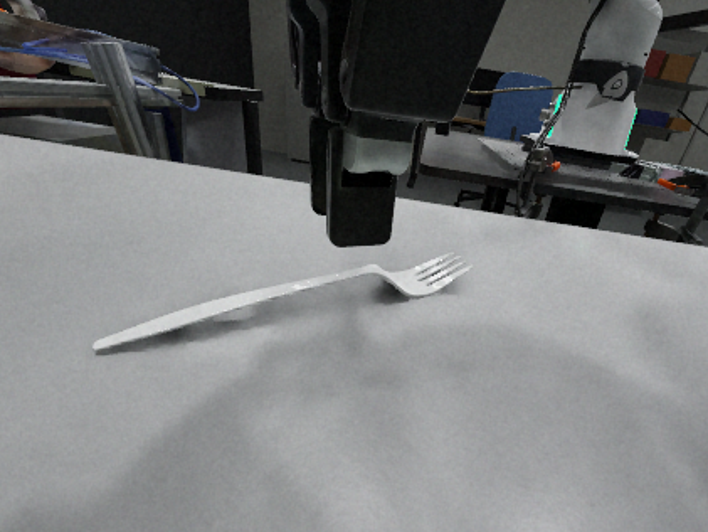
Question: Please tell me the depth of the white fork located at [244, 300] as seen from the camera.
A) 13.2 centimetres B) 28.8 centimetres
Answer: A

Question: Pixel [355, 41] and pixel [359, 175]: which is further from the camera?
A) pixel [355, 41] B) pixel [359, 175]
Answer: B

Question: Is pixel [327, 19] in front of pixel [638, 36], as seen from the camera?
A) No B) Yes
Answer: B

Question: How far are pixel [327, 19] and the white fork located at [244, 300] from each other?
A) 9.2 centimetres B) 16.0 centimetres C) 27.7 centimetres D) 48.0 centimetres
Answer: A

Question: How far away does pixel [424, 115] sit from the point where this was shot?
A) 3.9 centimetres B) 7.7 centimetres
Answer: B

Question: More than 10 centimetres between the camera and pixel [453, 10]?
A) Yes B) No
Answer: B

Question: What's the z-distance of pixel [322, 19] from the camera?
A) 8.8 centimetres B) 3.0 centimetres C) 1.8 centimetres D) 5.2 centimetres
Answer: A

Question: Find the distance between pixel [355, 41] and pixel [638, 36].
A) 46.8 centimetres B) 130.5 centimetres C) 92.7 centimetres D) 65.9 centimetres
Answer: D

